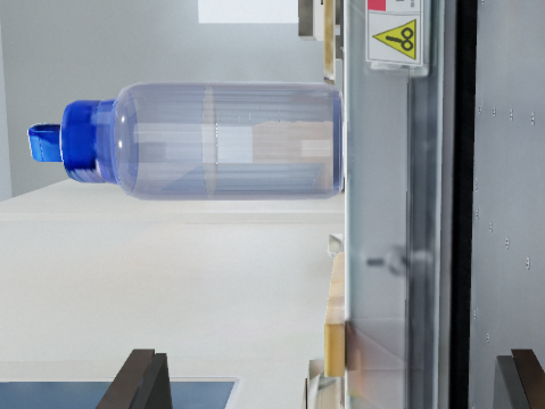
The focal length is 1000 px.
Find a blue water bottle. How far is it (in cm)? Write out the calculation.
Pixel: (164, 135)
Endpoints: (95, 140), (343, 140)
Apparent span = 343 - 95 = 248 px
Real span ≈ 20.5 cm
Distance = focal length * real span / apparent span = 1000 * 20.5 / 248 = 82.7 cm
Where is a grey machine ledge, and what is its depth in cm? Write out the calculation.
Pixel: (407, 97)
Endpoints: (345, 222), (472, 222)
Apparent span = 472 - 345 = 127 px
Real span ≈ 10.7 cm
Distance = focal length * real span / apparent span = 1000 * 10.7 / 127 = 84.3 cm
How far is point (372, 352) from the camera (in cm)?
85.0
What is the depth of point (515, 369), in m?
0.184
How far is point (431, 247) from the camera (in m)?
0.831
